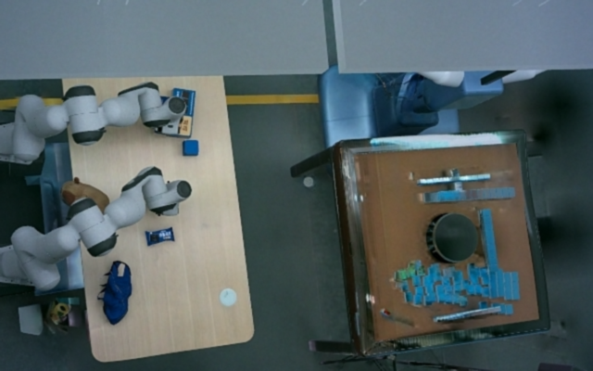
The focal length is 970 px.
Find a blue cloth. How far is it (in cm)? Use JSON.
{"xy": [121, 292], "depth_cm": 401.5}
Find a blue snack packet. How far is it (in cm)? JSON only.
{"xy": [167, 234], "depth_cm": 414.3}
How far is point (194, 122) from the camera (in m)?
4.261
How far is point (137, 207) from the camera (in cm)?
355.8
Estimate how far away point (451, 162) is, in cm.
455.9
